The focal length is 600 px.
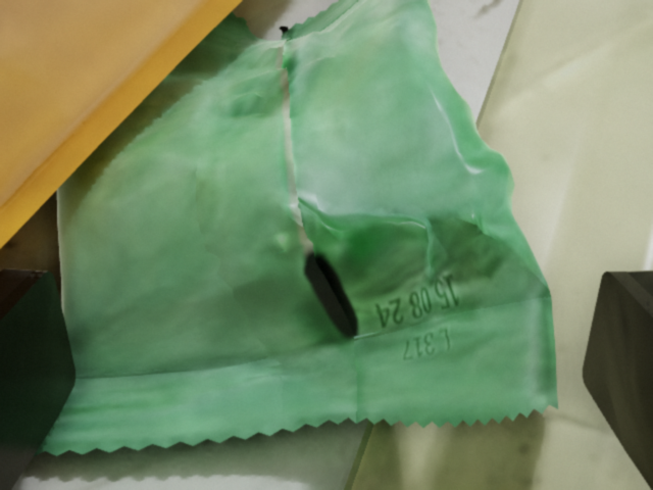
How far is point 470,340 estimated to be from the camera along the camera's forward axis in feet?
0.30

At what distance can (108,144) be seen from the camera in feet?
0.33

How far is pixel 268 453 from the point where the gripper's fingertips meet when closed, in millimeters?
34

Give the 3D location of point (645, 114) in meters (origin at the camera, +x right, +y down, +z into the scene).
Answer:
(0.073, -0.030, 0.137)

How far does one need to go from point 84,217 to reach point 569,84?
11.1cm

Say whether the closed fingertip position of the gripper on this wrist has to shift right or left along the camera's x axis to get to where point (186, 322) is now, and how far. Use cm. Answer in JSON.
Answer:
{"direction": "left", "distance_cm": 2.3}

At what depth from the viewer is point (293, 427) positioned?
0.10 metres

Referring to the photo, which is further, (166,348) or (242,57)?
(242,57)

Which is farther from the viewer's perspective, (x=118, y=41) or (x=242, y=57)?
(x=242, y=57)

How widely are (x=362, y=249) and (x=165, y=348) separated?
0.04 m

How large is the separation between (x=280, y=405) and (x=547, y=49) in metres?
0.11

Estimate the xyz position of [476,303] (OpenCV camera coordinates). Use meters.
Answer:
(0.023, 0.009, 0.091)

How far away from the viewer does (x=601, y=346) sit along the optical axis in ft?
0.31

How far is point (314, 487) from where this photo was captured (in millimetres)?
111

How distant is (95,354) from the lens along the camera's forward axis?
102 millimetres

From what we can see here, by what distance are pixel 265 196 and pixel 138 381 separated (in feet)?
0.14

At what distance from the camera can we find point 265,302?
9.1cm

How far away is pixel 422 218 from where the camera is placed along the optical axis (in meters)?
0.09

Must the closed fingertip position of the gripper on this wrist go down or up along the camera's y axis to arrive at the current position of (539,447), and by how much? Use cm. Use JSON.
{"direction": "down", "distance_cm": 3.1}

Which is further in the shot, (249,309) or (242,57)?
(242,57)

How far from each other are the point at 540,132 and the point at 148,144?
0.09 m

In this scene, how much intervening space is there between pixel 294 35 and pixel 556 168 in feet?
0.22

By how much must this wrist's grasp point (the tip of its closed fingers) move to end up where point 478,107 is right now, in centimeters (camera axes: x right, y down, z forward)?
(3.5, -3.9, 3.1)

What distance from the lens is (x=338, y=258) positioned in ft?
0.28

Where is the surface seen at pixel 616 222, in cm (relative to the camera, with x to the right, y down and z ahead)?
(6.2, -0.5, 12.7)
